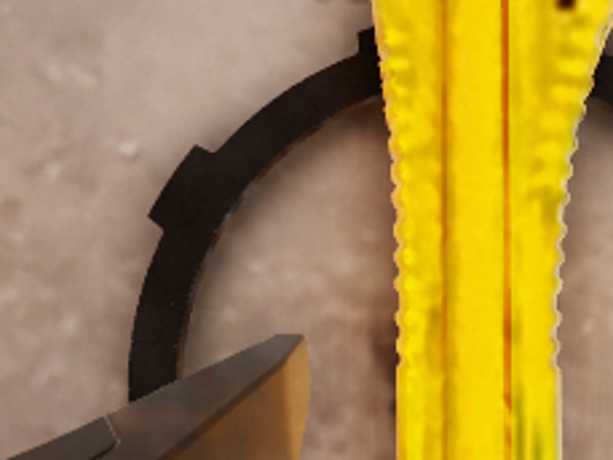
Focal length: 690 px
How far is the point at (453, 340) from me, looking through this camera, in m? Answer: 0.097
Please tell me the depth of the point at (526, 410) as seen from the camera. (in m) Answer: 0.093
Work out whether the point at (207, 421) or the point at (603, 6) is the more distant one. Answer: point at (603, 6)
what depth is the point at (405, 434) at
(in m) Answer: 0.096
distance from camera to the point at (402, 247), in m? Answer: 0.100
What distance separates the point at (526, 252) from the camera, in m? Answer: 0.095
